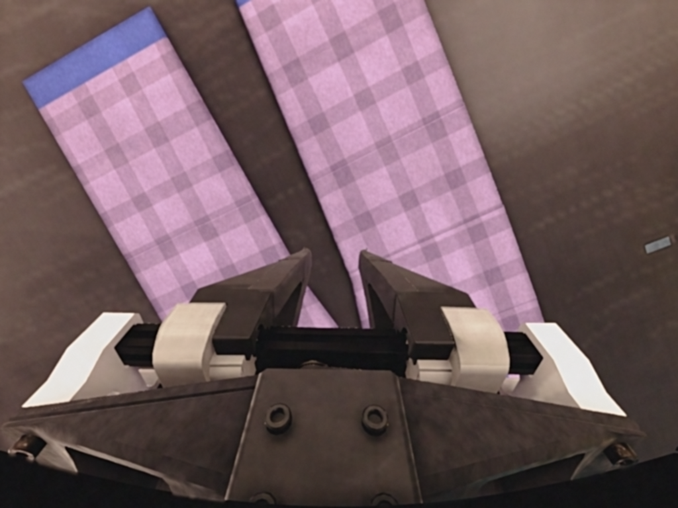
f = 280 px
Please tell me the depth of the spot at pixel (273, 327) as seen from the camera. Approximately 9.2 cm
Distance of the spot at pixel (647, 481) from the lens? Approximately 1.2 cm
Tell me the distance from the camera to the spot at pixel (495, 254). Approximately 23.1 cm
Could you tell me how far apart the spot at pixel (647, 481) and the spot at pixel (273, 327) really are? Approximately 8.8 cm
